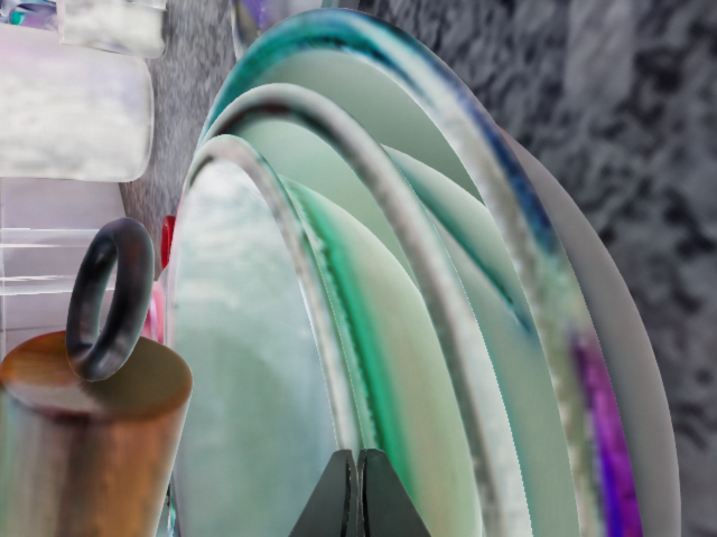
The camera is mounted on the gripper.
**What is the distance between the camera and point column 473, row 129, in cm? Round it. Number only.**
10

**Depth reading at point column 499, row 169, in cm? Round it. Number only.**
9

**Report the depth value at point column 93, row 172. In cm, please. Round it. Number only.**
67

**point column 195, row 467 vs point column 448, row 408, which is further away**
point column 195, row 467

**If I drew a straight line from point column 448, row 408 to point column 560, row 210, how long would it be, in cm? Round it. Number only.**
5

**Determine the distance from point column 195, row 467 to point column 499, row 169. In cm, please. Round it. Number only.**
23

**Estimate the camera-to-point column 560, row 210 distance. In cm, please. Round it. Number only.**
11

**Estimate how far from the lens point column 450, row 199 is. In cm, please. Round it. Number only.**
13

